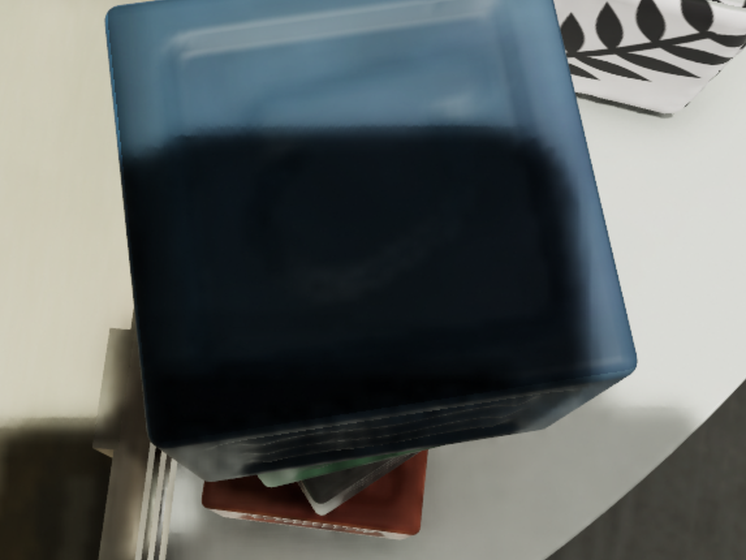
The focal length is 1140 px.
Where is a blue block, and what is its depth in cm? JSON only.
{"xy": [335, 188], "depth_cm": 12.8}
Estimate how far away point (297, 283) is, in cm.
12.5
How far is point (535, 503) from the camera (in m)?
0.326
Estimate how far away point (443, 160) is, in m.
0.129
